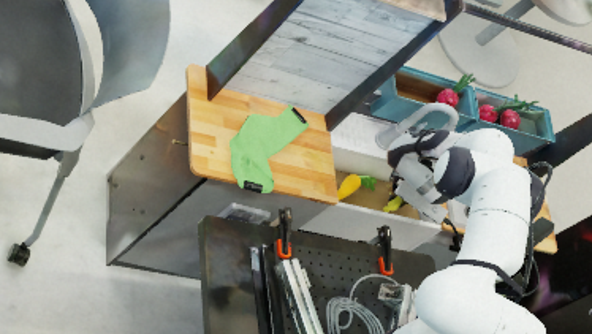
point-to-point distance the green towel near [257, 141]–pixel [377, 76]: 0.3 meters.
the green towel near [257, 141] depth value: 2.6 meters.
pixel [394, 129] depth: 2.8 meters.
sensor-to-pixel [285, 122] distance: 2.7 meters.
real distance pixel [322, 201] to pixel [160, 228]: 0.4 meters.
depth of pixel [377, 76]: 2.6 meters.
